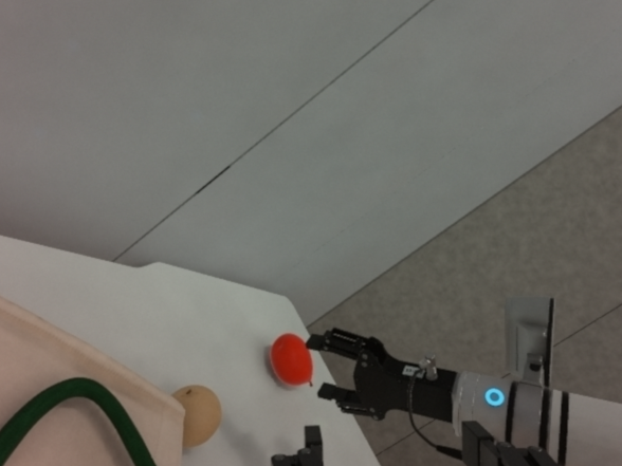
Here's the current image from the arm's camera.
(1) Please tell me the depth of pixel column 595, row 360 as seen from the camera. I need it in cm. A rough figure will do. Say it as you would aloud.
Solution: one hundred eight centimetres
(2) Camera-to-pixel column 331, row 417 range? I need it in cm. A rough figure will do. Say it as you would aloud.
Solution: seventy-nine centimetres
(3) At what distance from the camera does pixel column 522, row 201 appear? I need it in cm. A rough figure will do. Say it as you would aloud.
Solution: one hundred nine centimetres
(4) How far from the camera would you say pixel column 89, row 13 is? I need it in cm. A rough figure will do. Say it as you would aloud.
Solution: thirty-three centimetres
(5) How far is pixel column 406, row 147 from me, looking through this camera? I need it in cm. A rough figure will do. Say it as you would aloud.
Solution: seventy-four centimetres
(6) is pixel column 11, row 433 more distant from the lens than pixel column 189, row 118
True or false?
Solution: false
(7) How far would I have to move to get from pixel column 89, row 13 to pixel column 522, row 201 in a straight line? I need it in cm. A rough figure will do. Say it as you would aloud.
Solution: one hundred four centimetres
